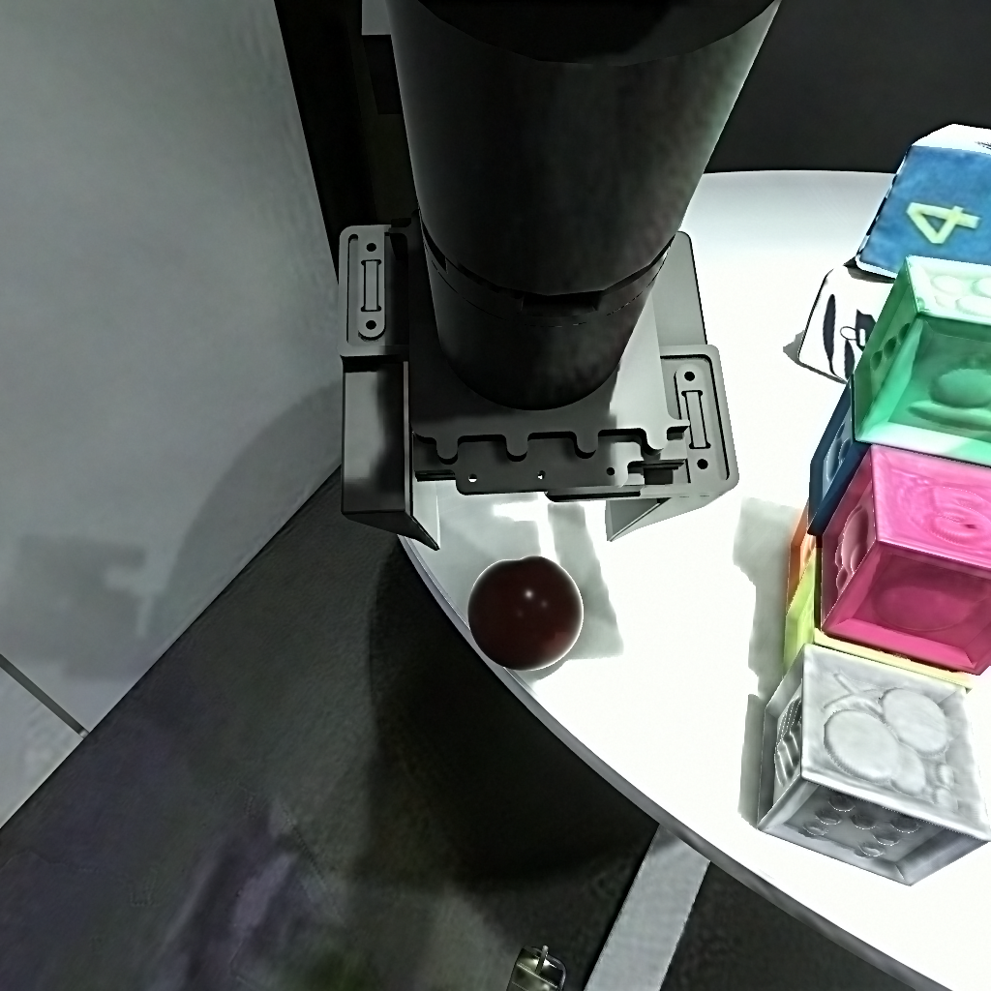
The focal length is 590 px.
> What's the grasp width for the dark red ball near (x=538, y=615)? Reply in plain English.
I'd put it at 53 millimetres.
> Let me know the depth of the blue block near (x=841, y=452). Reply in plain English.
Maybe 256 millimetres.
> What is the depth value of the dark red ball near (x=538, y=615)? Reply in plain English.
Maybe 252 millimetres.
